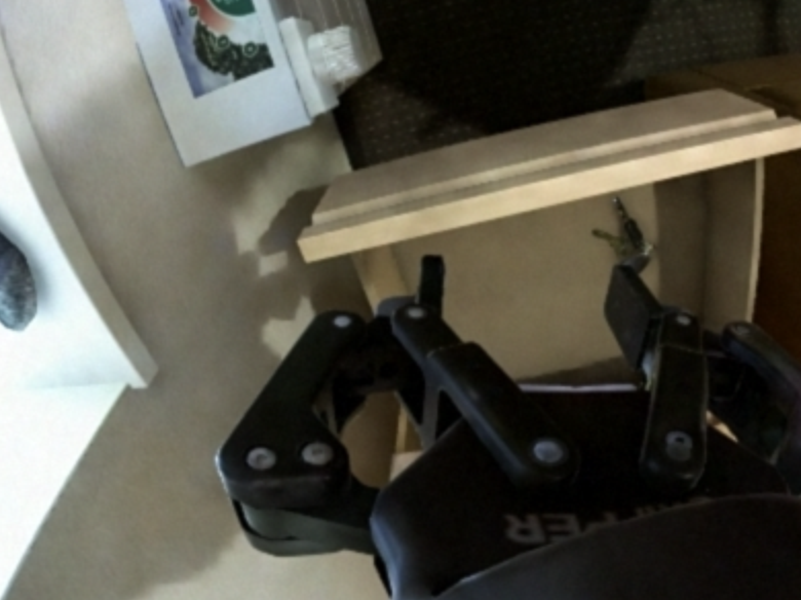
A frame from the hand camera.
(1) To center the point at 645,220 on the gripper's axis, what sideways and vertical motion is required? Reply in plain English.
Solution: Move 0.166 m to the right and 0.071 m down.
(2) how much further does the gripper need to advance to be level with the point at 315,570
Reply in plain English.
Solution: About 0.080 m, forward only.
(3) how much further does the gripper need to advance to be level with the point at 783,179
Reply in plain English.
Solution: About 0.281 m, forward only.
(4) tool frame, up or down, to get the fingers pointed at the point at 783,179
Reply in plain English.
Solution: It's down in the gripper's frame.
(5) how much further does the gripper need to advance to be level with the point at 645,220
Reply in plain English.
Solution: About 0.261 m, forward only.
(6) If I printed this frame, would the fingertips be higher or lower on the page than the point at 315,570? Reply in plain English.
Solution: In the frame, the fingertips appear higher than the point at 315,570.
